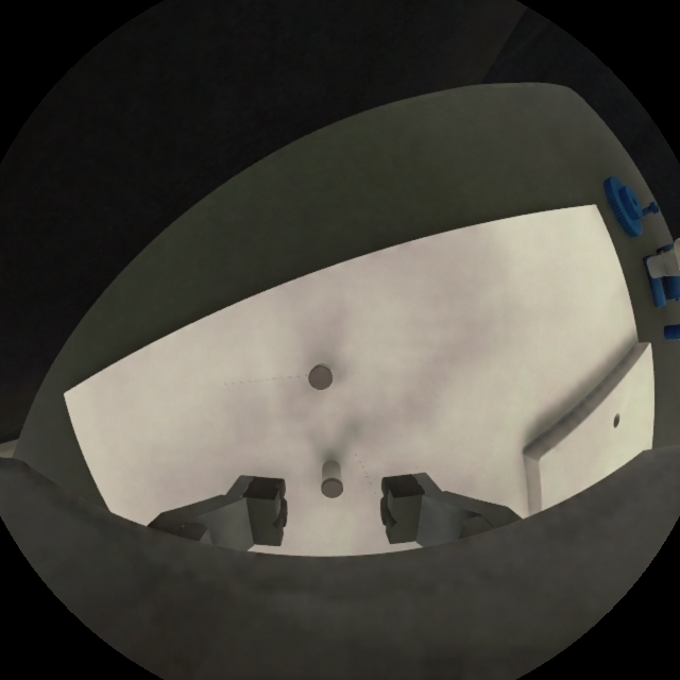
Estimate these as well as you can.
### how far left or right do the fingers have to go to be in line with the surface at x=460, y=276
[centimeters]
I'd say 5.5 centimeters to the right.

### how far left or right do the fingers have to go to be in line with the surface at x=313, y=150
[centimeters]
I'd say 1.0 centimeters to the left.

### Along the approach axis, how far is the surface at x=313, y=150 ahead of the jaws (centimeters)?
Still 2.4 centimeters.

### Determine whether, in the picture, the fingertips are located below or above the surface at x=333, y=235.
In the picture, the fingertips are below the surface at x=333, y=235.

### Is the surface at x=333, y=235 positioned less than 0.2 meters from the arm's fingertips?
yes

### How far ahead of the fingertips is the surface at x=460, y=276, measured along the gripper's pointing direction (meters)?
About 0.018 meters, forward only.

